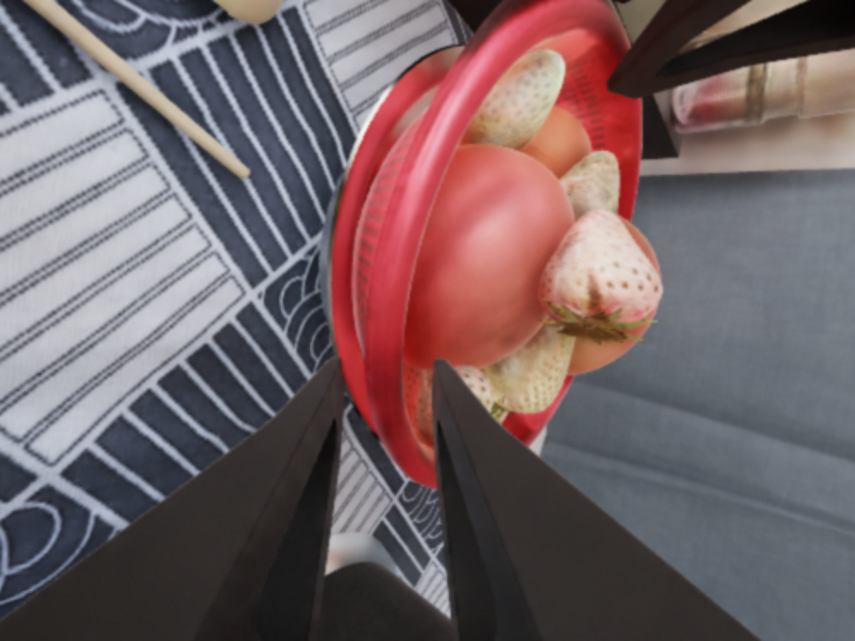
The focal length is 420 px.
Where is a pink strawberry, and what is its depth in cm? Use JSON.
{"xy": [578, 290], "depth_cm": 11.4}
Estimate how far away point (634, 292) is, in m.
0.109
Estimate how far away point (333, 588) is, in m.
0.180
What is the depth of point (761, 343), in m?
0.288
